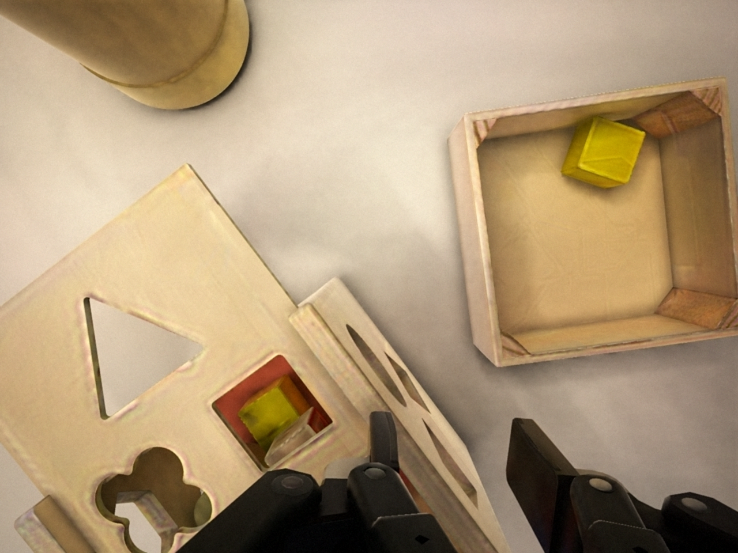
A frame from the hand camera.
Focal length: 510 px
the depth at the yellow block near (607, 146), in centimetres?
The camera is 28.2 cm from the yellow block near (607, 146).
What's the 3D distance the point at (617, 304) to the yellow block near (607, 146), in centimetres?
Around 9.9 cm, point to point.
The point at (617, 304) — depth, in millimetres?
The point at (617, 304) sits about 317 mm away.
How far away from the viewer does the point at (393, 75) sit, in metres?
Looks like 0.313 m.
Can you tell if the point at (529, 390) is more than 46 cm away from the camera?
no
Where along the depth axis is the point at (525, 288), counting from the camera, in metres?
The camera is 0.317 m from the point at (525, 288).
